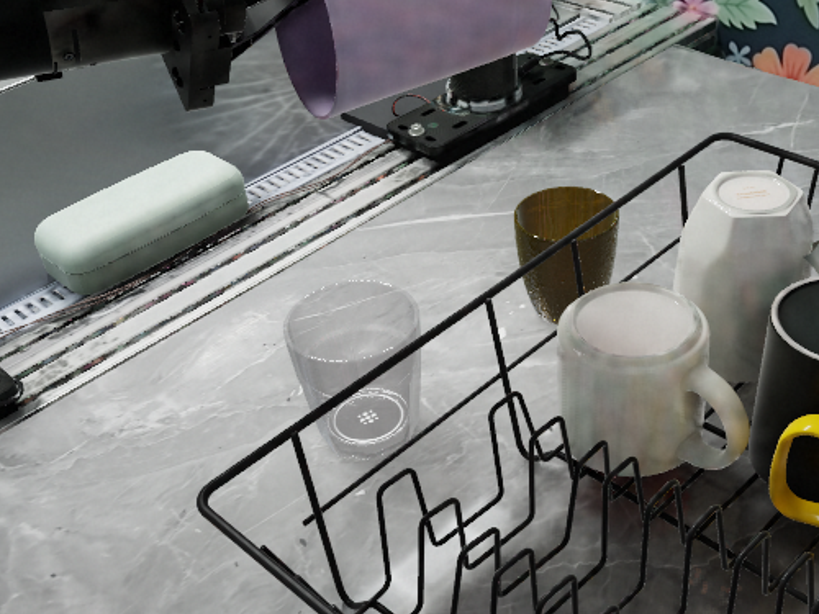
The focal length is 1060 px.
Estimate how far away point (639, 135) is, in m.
0.979
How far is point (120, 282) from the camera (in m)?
0.853
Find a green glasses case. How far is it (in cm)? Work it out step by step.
Location: (133, 207)
Opposite edges: (44, 268), (240, 174)
Size in pixels = √((240 − 44)² + (268 − 174)²) = 217 px
Physical size ≈ 17.4 cm
Depth = focal length × physical size ÷ size in pixels = 1060 × 17.4 ÷ 217 = 85.0 cm
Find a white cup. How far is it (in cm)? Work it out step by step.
Location: (657, 343)
Opposite edges: (641, 281), (659, 473)
Size in pixels = √((659 − 641)² + (473 − 281)²) = 193 px
Physical size ≈ 11.1 cm
Depth = focal length × physical size ÷ size in pixels = 1060 × 11.1 ÷ 193 = 61.0 cm
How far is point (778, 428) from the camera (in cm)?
56.6
